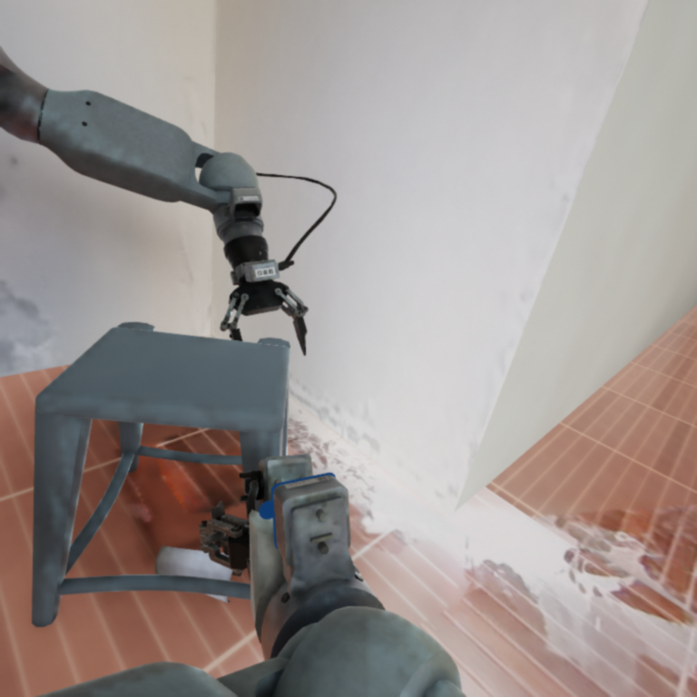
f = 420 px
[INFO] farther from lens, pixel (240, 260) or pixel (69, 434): pixel (240, 260)
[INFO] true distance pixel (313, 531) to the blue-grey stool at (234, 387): 250 mm
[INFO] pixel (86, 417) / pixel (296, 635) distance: 305 mm
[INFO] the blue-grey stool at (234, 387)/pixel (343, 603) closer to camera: pixel (343, 603)
